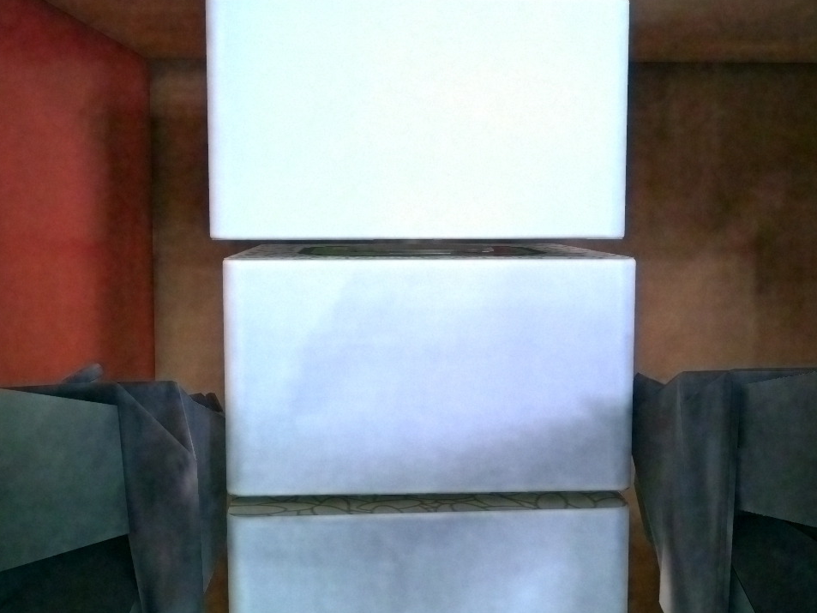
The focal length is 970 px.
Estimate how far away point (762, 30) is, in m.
0.128
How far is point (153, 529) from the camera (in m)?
0.074
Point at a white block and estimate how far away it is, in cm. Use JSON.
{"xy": [315, 357], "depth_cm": 8.5}
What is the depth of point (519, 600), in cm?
8.9
